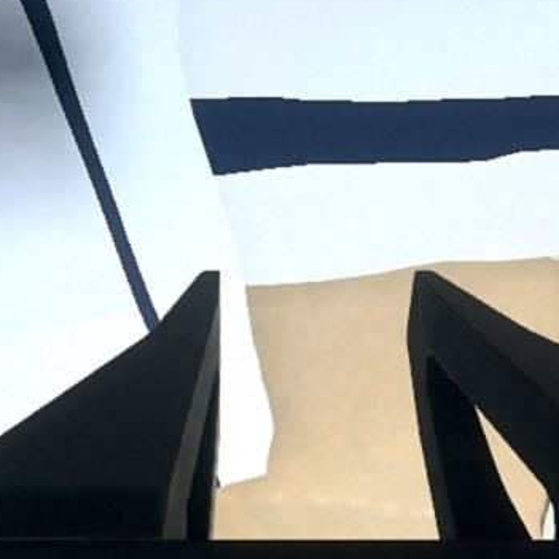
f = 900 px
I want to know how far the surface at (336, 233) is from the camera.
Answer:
I'd estimate 0.26 m.
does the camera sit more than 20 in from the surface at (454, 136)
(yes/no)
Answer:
no
